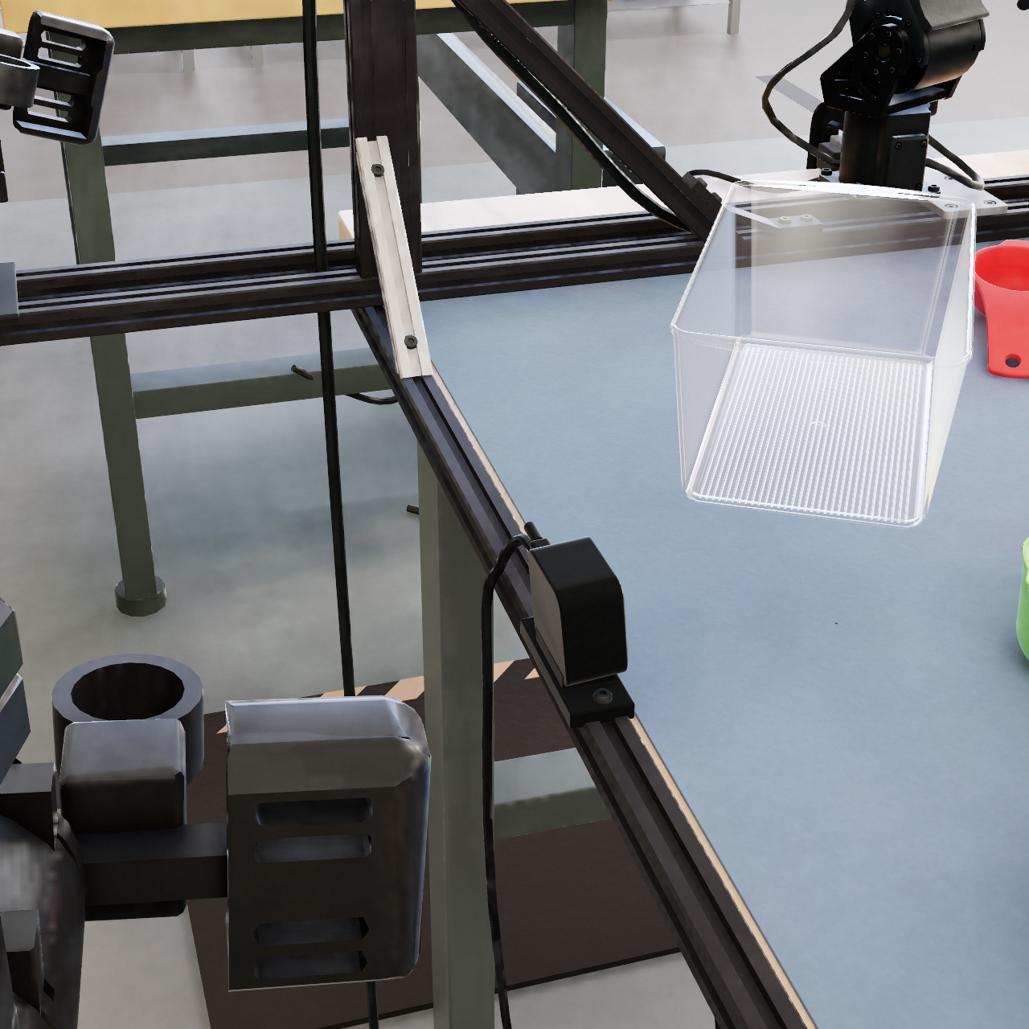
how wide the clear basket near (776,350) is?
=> 14 centimeters
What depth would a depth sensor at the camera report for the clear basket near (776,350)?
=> 75 centimeters
